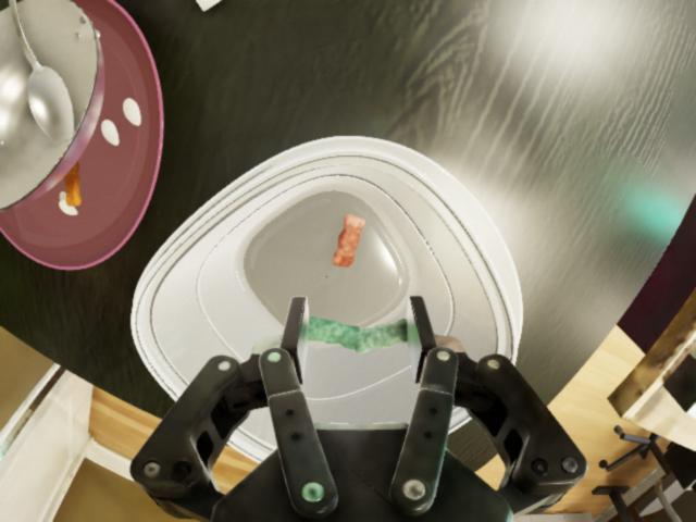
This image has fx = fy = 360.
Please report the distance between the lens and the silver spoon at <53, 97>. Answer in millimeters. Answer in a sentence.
It's about 155 mm away.

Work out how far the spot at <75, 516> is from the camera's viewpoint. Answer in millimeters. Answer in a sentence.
The camera is 1017 mm from the spot at <75, 516>.

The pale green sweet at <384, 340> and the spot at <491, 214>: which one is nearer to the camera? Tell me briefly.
Closer: the pale green sweet at <384, 340>

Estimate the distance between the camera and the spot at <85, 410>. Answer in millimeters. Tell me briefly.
Depth: 1171 mm.

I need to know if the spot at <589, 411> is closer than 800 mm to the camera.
No

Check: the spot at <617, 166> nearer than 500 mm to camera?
Yes

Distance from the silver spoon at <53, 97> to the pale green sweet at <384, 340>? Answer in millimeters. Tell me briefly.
Straight line: 244 mm.

